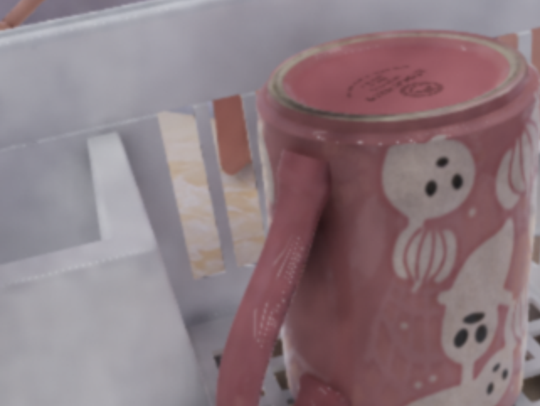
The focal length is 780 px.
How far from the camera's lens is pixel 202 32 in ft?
0.984

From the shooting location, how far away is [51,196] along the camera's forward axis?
0.304 m

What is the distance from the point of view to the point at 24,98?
290 mm

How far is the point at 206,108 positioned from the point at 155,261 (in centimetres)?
10.2

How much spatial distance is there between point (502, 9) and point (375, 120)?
150 millimetres

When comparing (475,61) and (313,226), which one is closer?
(313,226)

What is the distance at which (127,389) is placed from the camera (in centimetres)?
23.6

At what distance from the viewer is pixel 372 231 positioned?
22.3cm

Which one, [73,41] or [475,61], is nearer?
[475,61]

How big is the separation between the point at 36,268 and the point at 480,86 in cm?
13.9

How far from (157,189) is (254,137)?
4.5 cm

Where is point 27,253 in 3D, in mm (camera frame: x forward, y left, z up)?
(307, 97, -20)

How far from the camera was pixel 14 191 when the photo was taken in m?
0.298

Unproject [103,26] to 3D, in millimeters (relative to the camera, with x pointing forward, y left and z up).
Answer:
(288, 62, 65)

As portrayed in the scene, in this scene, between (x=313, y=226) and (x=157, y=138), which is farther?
(x=157, y=138)

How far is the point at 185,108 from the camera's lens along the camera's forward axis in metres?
0.619

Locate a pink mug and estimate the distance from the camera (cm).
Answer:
(438, 314), 23.5 cm

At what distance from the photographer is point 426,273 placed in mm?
228
